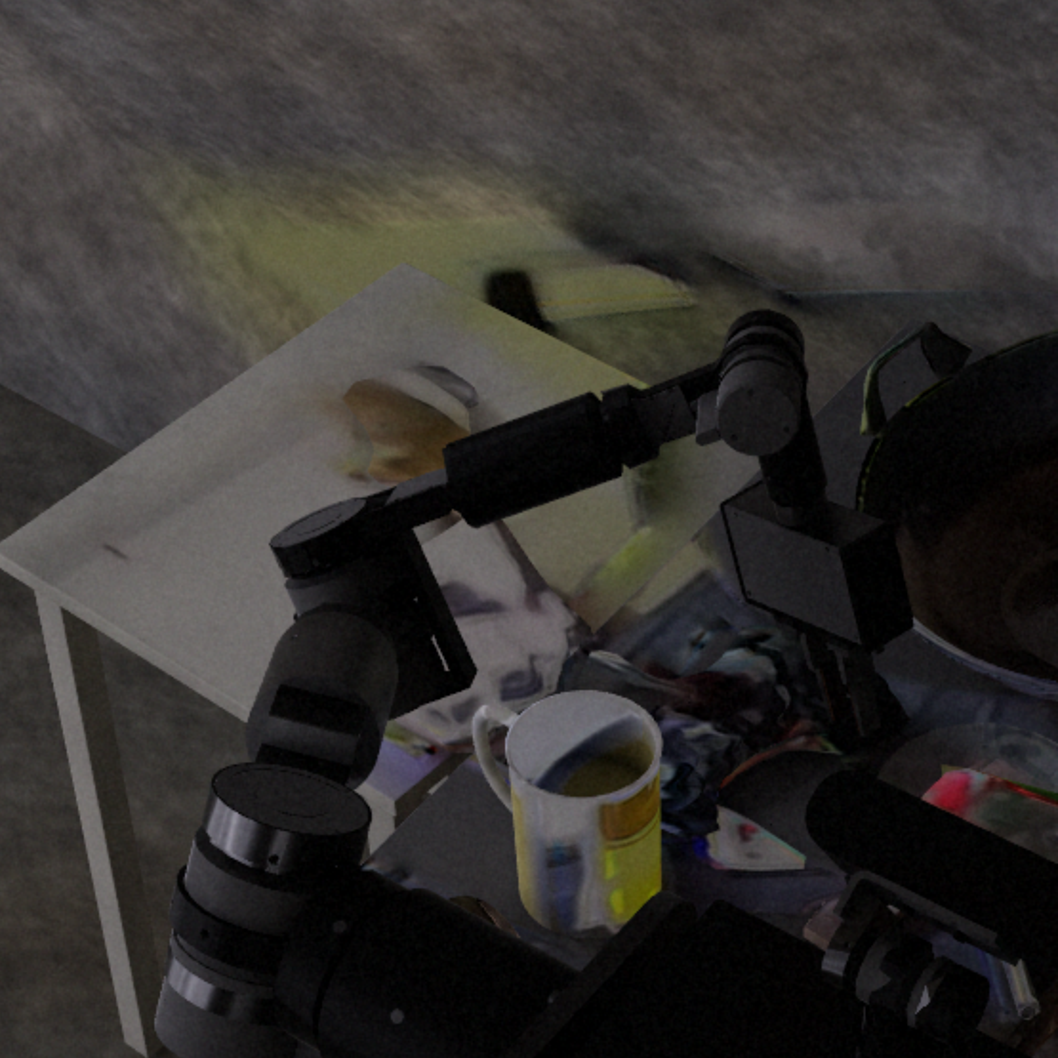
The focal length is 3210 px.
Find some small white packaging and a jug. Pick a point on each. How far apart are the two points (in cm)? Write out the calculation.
Small white packaging: at (757, 851), depth ~ 246.2 cm
Jug: at (603, 813), depth ~ 232.3 cm
Difference across the image ~ 13.2 cm
Depth difference = 246.2 - 232.3 = 13.9 cm
Distance = sqrt(difference across the image**2 + depth difference**2) = sqrt(13.2**2 + 13.9**2) = 19.2 cm
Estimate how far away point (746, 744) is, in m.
2.52
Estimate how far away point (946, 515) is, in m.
2.66
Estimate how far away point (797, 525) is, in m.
2.24
